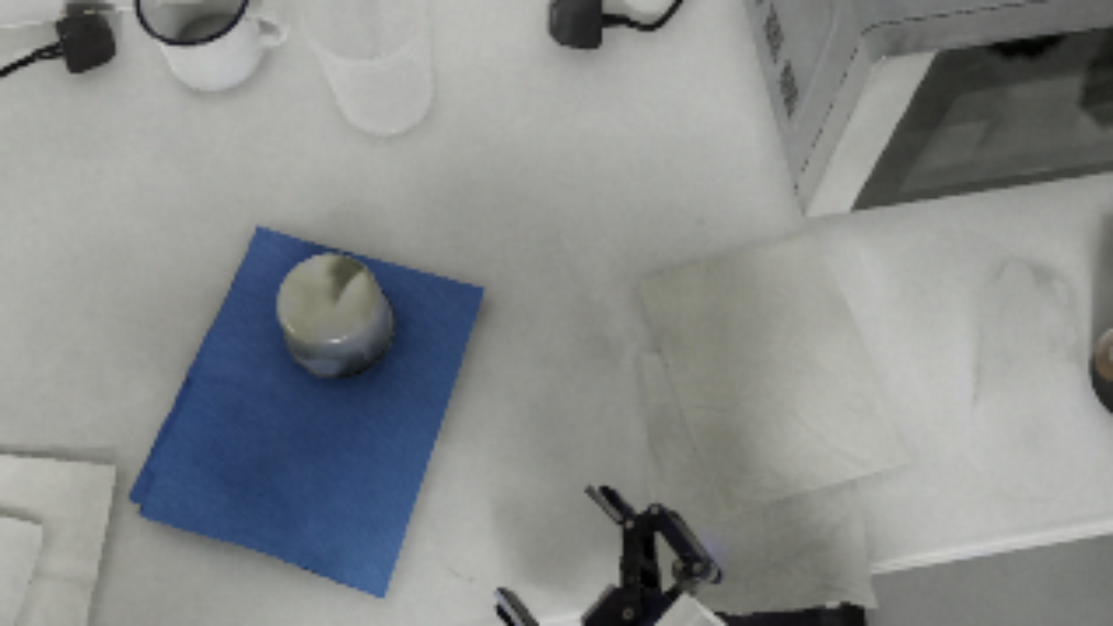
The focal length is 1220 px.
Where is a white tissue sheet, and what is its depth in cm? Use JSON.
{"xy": [764, 410], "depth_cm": 91.7}
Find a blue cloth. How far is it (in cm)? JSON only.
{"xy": [344, 449], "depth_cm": 91.3}
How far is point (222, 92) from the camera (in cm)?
103.9
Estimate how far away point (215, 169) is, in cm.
101.1
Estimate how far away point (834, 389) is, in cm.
92.3
